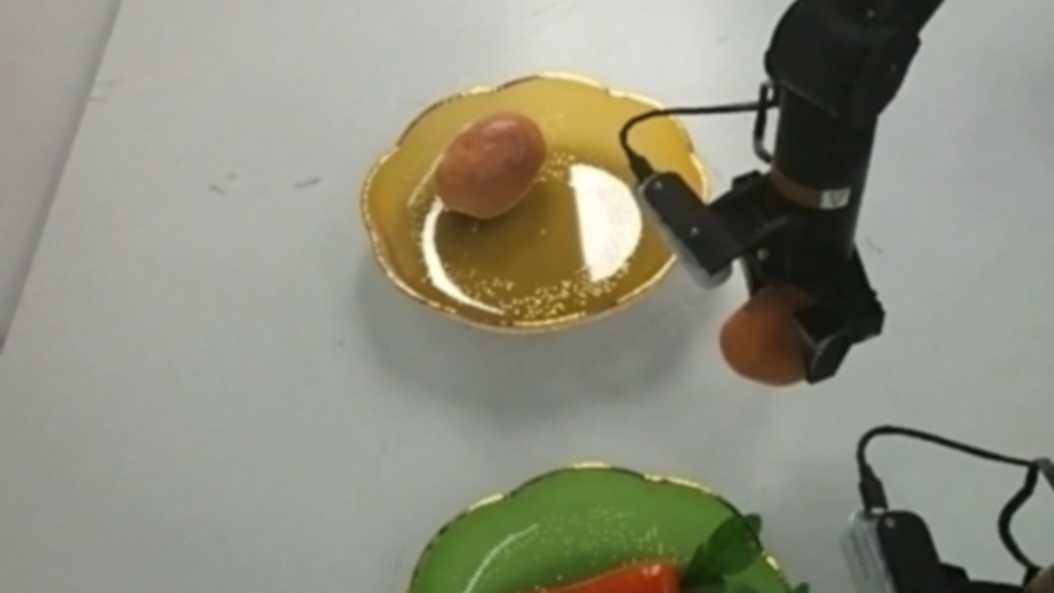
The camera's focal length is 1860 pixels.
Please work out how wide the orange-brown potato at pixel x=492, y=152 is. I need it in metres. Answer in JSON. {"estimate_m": 0.06}
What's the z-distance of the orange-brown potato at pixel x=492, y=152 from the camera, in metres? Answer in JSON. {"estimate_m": 1.34}
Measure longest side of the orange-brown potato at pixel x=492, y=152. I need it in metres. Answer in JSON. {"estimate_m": 0.09}
